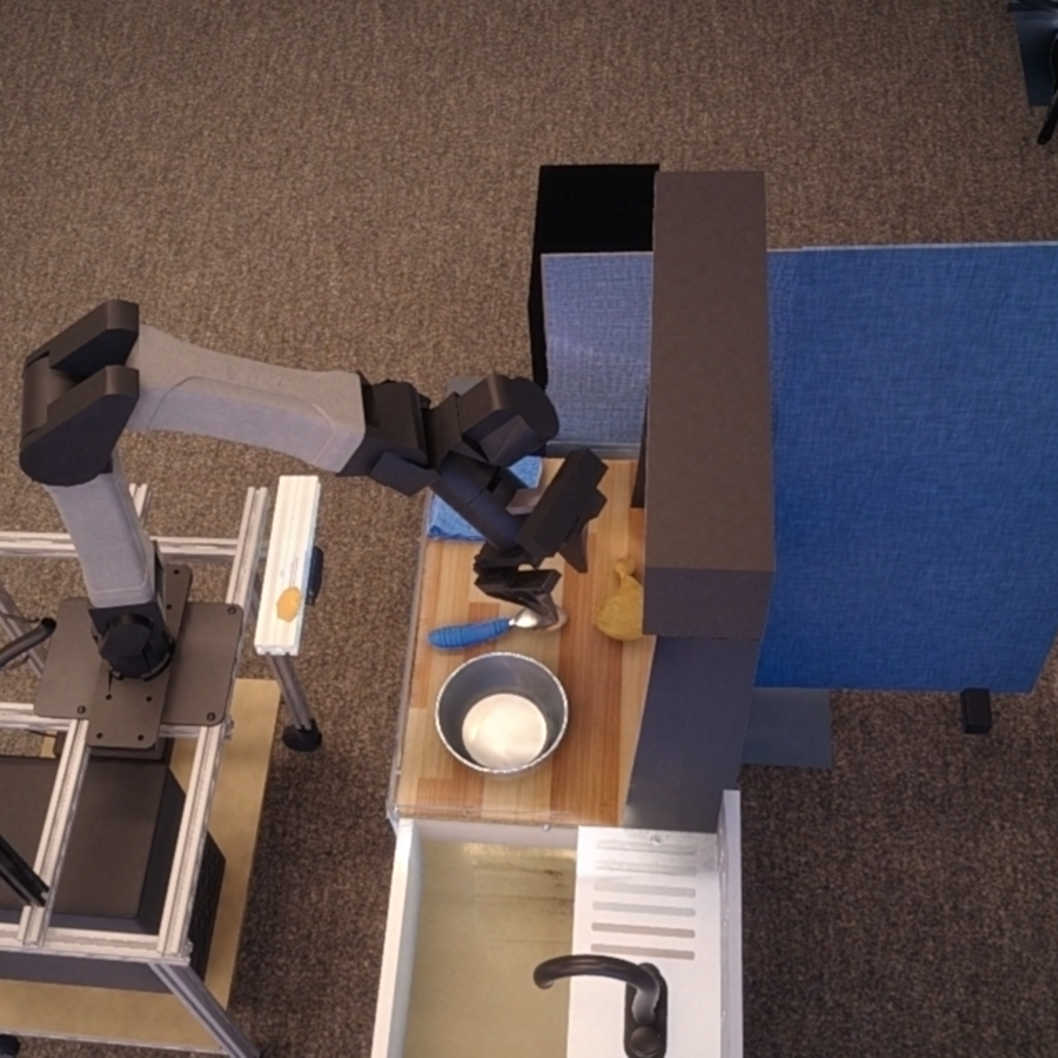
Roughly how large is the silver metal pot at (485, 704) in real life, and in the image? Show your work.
True size ≈ 11.9 cm
Edge pixels: (457, 668), (548, 759)
Size in the image = √((548 - 457)² + (759 - 668)²) = 129 px
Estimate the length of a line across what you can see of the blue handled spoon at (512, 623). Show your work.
True size ≈ 13.2 cm
Edge pixels: (427, 639), (565, 614)
Size in the image = √((565 - 427)² + (639 - 614)²) = 140 px
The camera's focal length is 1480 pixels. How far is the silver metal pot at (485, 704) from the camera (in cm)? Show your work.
Depth = focal length × true size / size in the image = 1480 × 11.9 / 129 = 136.5 cm
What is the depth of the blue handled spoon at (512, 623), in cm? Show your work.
Depth = focal length × true size / size in the image = 1480 × 13.2 / 140 = 139.5 cm
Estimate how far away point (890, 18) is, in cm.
253.6
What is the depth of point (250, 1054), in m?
1.638
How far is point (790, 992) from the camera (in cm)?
169.2
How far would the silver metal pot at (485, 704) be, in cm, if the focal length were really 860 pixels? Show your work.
Depth = focal length × true size / size in the image = 860 × 11.9 / 129 = 79.3 cm
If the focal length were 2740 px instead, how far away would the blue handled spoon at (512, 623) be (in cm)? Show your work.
Depth = focal length × true size / size in the image = 2740 × 13.2 / 140 = 258.3 cm
